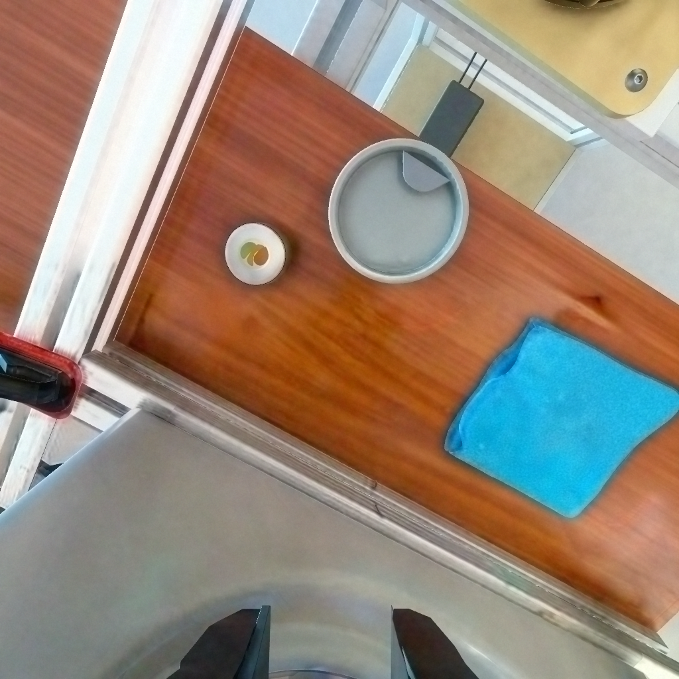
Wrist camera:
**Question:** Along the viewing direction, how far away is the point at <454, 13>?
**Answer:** 19.1 cm

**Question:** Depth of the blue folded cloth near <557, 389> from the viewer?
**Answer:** 27.2 cm

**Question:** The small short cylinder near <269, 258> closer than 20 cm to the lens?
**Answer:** no

